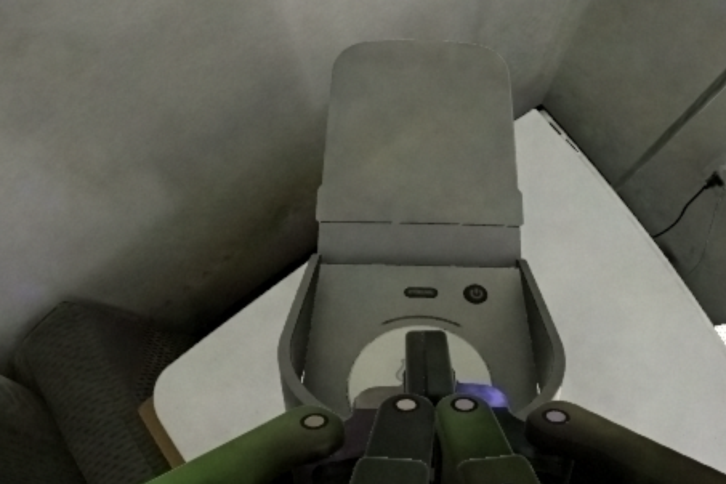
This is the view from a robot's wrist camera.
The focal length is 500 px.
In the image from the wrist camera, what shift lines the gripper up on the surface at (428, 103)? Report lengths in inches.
Right by 0 in, up by 3 in
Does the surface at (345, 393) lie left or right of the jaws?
Left
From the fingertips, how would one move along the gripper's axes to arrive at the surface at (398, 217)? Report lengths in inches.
Left by 0 in, up by 1 in, forward by 5 in
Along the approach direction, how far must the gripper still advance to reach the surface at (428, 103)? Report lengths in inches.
7 in
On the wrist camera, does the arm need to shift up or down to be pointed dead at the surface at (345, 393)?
Down
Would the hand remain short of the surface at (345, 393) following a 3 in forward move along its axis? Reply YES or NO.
NO
